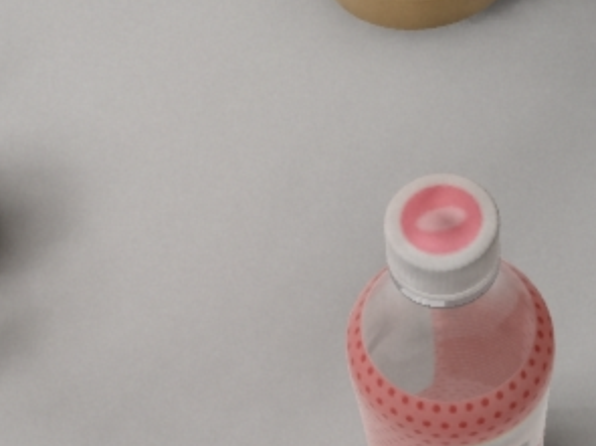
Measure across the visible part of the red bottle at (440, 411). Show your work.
Real span ~ 5.8 cm
Edges: (362, 417), (547, 404)
Span in pixels = sqrt((547 - 362)**2 + (417 - 404)**2) = 185 px
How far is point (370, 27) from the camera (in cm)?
64.4
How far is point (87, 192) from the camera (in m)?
0.631
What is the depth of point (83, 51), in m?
0.670
